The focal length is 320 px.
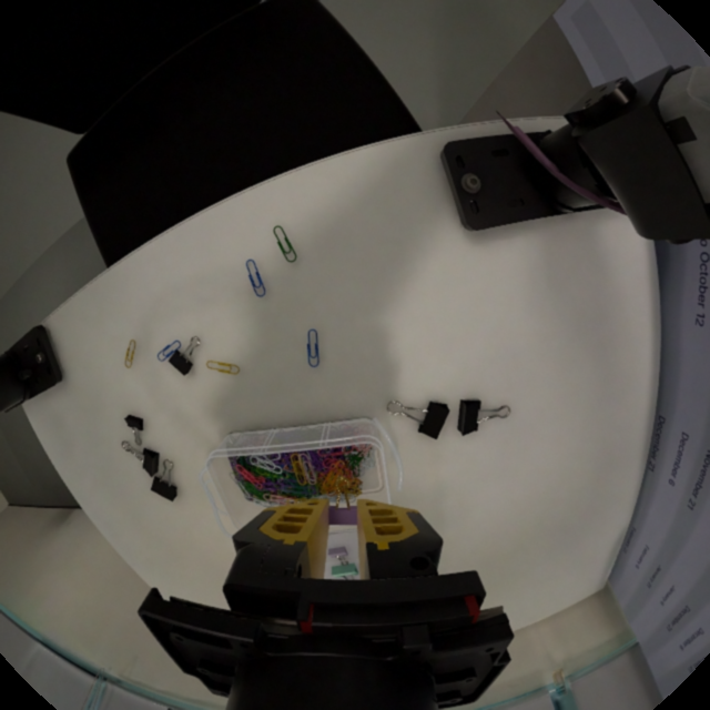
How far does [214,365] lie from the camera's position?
0.249m

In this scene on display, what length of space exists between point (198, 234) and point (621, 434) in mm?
476

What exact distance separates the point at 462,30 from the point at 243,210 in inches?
50.23

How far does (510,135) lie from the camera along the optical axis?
181mm

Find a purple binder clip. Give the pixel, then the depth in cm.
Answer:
(345,513), 14.8 cm

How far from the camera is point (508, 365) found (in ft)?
0.815

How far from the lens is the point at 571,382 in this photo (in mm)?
253

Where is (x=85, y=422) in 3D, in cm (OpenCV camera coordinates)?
(-30.9, 7.7, 26.9)

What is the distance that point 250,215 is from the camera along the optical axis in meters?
0.215

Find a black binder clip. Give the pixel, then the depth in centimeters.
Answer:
[467,424], 25.1 centimeters

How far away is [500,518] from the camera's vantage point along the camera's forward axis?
301 millimetres

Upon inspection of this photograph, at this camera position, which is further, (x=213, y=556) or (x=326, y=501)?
(x=213, y=556)

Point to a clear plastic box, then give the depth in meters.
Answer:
(276, 437), 0.243 meters

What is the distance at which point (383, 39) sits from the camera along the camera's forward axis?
28.26 inches

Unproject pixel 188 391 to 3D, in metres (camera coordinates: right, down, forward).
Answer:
(-0.148, 0.032, 0.256)

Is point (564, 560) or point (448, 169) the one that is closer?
point (448, 169)

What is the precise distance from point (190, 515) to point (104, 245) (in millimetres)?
524

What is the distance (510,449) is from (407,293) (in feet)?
0.593

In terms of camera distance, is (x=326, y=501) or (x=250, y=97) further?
(x=250, y=97)

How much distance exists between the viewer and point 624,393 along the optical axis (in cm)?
25.8
